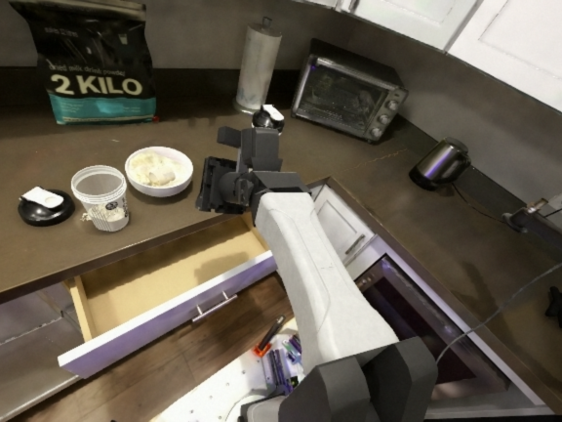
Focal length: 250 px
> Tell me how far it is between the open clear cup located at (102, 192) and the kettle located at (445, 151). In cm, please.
116.5 centimetres.
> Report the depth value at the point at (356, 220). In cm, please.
94.2 centimetres.
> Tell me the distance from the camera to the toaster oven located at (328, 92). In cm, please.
107.3 centimetres.
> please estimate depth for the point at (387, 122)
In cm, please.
114.0 centimetres.
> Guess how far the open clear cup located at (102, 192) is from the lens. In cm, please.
56.1 centimetres.
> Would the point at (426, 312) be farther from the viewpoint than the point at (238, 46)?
No.
